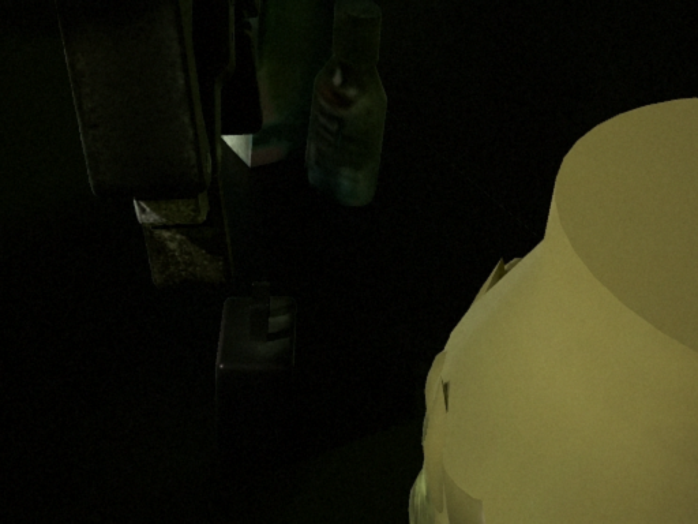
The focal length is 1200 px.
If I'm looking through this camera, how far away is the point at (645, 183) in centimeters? 22.3 centimetres
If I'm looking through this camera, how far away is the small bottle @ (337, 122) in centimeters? 52.4 centimetres
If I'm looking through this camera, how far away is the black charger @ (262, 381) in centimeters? 38.5 centimetres
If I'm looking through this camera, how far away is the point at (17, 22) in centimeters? 68.4 centimetres
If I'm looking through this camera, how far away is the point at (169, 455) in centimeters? 40.7 centimetres
